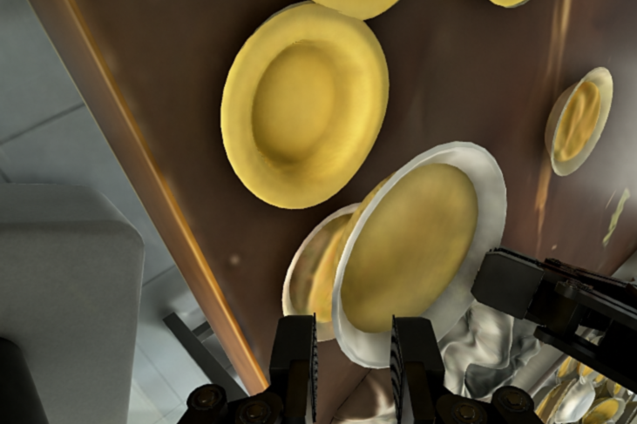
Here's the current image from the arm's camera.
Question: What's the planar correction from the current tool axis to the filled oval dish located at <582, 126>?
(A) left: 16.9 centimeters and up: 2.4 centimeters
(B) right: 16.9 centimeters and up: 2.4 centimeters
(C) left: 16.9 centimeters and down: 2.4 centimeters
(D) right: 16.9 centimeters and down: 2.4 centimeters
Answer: D

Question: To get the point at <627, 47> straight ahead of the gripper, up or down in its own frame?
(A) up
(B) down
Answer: A

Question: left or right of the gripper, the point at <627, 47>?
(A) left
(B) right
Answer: B

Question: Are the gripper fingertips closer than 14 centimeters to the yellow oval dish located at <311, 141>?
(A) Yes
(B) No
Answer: A

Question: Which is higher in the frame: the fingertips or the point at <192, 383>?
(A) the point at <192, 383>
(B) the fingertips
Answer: B

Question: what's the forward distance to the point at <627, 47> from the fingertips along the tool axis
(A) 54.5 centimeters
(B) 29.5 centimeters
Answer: B

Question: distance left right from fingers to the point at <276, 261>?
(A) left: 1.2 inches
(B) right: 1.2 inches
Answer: A

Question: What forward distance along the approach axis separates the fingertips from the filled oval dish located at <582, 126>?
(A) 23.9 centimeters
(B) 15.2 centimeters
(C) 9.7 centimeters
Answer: A

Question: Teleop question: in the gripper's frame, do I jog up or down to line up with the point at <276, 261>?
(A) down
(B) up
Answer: A

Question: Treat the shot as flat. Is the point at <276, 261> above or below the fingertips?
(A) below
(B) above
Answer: B

